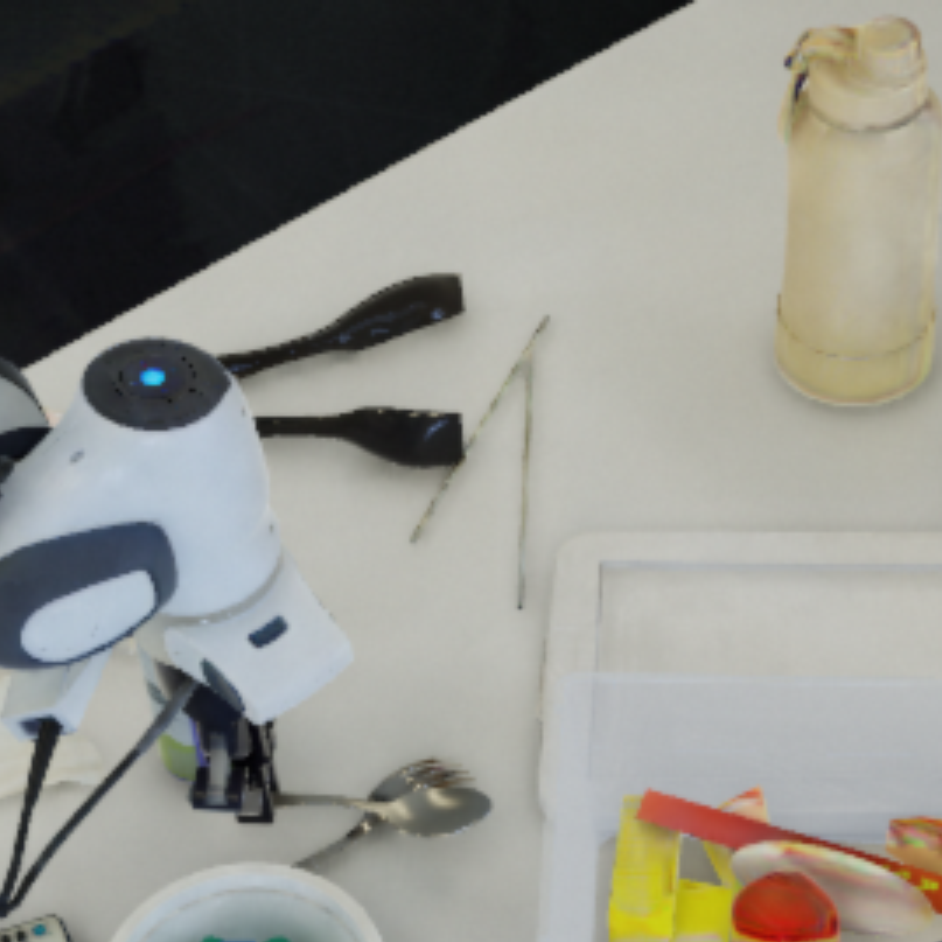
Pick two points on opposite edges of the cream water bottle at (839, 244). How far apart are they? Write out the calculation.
Actual span ≈ 9.2 cm
Endpoints: (784, 242), (937, 249)
Span in the image = √((937 − 784)² + (249 − 242)²) = 153 px
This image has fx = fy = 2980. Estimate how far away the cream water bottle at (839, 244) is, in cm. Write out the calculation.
Distance from the camera = focal length × actual span ÷ span in the image = 2980 × 9.2 ÷ 153 = 179.2 cm
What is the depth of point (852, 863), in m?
1.611
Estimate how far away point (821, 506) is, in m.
1.838
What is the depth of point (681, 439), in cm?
189.5
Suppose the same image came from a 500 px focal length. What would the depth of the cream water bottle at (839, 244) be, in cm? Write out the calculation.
Distance from the camera = focal length × actual span ÷ span in the image = 500 × 9.2 ÷ 153 = 30.1 cm
